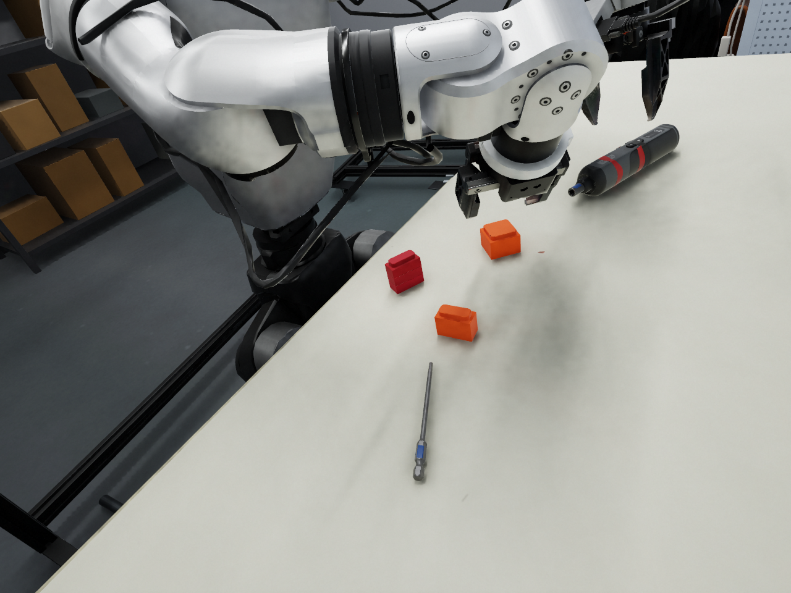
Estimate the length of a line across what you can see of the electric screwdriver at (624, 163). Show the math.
Physical size ≈ 3.5 cm
Edge pixels: (615, 149), (631, 175)
Apparent size = √((631 − 615)² + (175 − 149)²) = 31 px
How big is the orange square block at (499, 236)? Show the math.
Physical size ≈ 3.7 cm
Edge pixels: (495, 221), (505, 256)
Apparent size = √((505 − 495)² + (256 − 221)²) = 36 px
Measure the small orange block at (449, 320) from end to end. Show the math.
Physical size ≈ 3.7 cm
Edge pixels: (434, 317), (477, 326)
Apparent size = √((477 − 434)² + (326 − 317)²) = 44 px
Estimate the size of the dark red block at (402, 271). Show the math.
Physical size ≈ 3.6 cm
Edge pixels: (388, 279), (420, 263)
Apparent size = √((420 − 388)² + (279 − 263)²) = 36 px
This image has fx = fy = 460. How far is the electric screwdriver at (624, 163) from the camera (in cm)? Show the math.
Depth = focal length × physical size ÷ apparent size = 460 × 3.5 ÷ 31 = 51.9 cm
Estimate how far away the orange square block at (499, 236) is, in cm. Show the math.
Depth = focal length × physical size ÷ apparent size = 460 × 3.7 ÷ 36 = 47.3 cm
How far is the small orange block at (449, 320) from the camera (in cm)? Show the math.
Depth = focal length × physical size ÷ apparent size = 460 × 3.7 ÷ 44 = 38.7 cm
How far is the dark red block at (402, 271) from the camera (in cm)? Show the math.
Depth = focal length × physical size ÷ apparent size = 460 × 3.6 ÷ 36 = 46.0 cm
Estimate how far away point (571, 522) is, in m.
0.260
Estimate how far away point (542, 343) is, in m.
0.368
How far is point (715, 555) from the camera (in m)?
0.235
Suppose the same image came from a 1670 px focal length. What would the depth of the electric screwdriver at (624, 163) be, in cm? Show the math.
Depth = focal length × physical size ÷ apparent size = 1670 × 3.5 ÷ 31 = 188.5 cm
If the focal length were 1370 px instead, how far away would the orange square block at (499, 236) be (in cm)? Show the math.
Depth = focal length × physical size ÷ apparent size = 1370 × 3.7 ÷ 36 = 140.8 cm
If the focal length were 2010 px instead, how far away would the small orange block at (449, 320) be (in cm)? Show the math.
Depth = focal length × physical size ÷ apparent size = 2010 × 3.7 ÷ 44 = 169.0 cm
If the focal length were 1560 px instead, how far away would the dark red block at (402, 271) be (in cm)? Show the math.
Depth = focal length × physical size ÷ apparent size = 1560 × 3.6 ÷ 36 = 156.0 cm
